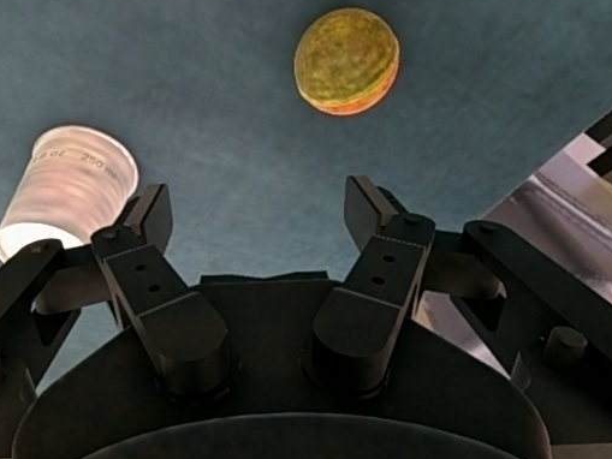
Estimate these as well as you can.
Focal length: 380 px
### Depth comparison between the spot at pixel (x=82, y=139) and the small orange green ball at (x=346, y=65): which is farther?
From the camera's viewpoint, the farther of the spot at pixel (x=82, y=139) and the small orange green ball at (x=346, y=65) is the spot at pixel (x=82, y=139).

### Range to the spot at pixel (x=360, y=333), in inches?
Measured from the camera, the spot at pixel (x=360, y=333) is 2.6 in away.

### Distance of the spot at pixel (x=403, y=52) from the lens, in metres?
Along the camera's viewing axis, the spot at pixel (x=403, y=52) is 0.226 m out.

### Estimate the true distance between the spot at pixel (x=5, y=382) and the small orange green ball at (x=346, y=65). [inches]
The vector from the spot at pixel (x=5, y=382) to the small orange green ball at (x=346, y=65) has a length of 6.7 in.

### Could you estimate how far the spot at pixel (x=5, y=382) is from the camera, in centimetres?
In camera coordinates, the spot at pixel (x=5, y=382) has a depth of 6.6 cm.

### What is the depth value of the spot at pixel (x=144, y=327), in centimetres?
In this image, the depth of the spot at pixel (x=144, y=327) is roughly 6.2 cm.

